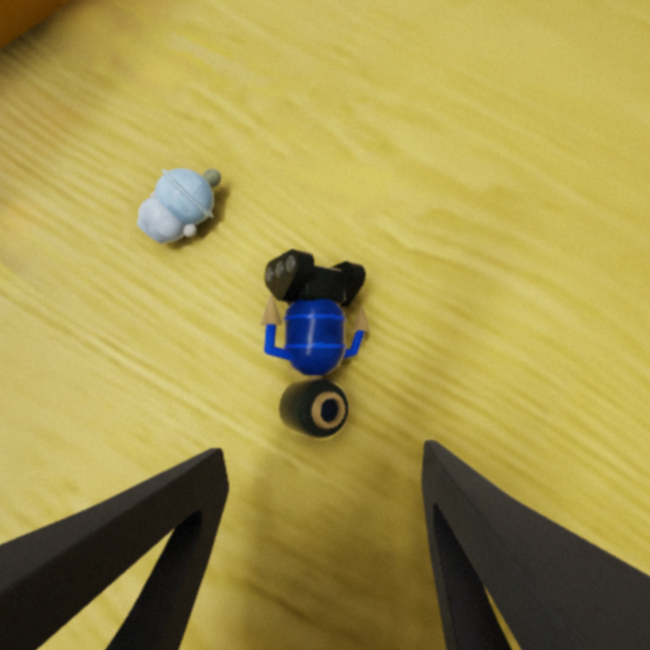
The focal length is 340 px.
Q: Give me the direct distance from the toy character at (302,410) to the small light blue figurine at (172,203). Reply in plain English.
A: Somewhere around 9.3 cm.
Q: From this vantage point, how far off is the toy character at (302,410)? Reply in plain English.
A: Its depth is about 11.0 cm.
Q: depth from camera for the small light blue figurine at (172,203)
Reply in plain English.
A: Around 14.1 cm.
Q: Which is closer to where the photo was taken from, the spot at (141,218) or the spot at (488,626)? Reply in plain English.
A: The nearer one is the spot at (488,626).
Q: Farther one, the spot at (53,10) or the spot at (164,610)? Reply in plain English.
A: The spot at (53,10) is more distant.
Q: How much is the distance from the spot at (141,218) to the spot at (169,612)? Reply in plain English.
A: I get 12.8 cm.
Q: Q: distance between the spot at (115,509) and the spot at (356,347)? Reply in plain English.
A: Approximately 8.9 cm.
